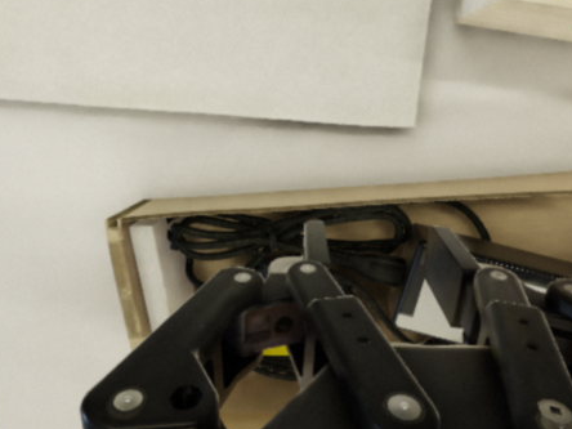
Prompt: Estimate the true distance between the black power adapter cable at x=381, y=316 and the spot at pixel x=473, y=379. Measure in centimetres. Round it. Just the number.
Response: 12

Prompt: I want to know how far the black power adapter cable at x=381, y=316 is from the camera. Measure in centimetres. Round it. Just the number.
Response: 21

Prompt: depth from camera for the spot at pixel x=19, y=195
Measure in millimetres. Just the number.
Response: 253

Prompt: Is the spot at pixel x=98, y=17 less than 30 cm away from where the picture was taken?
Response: Yes

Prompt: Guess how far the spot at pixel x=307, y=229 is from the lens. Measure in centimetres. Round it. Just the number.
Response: 16

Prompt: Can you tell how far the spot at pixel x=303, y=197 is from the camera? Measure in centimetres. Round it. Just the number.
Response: 21

